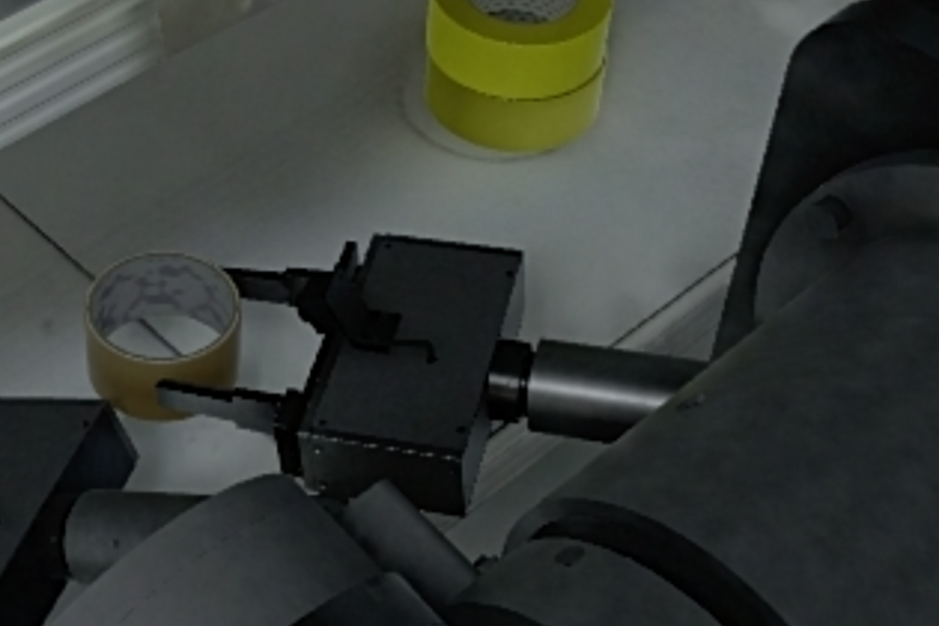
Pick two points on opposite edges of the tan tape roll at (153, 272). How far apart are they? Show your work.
True span ≈ 9.7 cm
Edges: (162, 250), (162, 422)
Span in pixels = 422 − 250 = 172 px
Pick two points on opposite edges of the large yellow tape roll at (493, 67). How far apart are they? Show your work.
True span ≈ 12.1 cm
Edges: (429, 10), (607, 26)
Span in pixels = √((607 − 429)² + (26 − 10)²) = 179 px
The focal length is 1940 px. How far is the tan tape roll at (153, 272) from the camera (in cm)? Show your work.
Depth = focal length × true span / span in pixels = 1940 × 9.7 / 172 = 109.4 cm
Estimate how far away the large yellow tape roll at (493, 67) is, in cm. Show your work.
Depth = focal length × true span / span in pixels = 1940 × 12.1 / 179 = 131.1 cm
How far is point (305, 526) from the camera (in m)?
0.394
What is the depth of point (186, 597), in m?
0.371
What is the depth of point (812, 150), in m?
0.499
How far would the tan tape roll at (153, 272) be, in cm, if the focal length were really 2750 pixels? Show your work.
Depth = focal length × true span / span in pixels = 2750 × 9.7 / 172 = 155.1 cm
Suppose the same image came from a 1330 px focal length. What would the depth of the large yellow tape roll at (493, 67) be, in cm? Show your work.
Depth = focal length × true span / span in pixels = 1330 × 12.1 / 179 = 89.9 cm
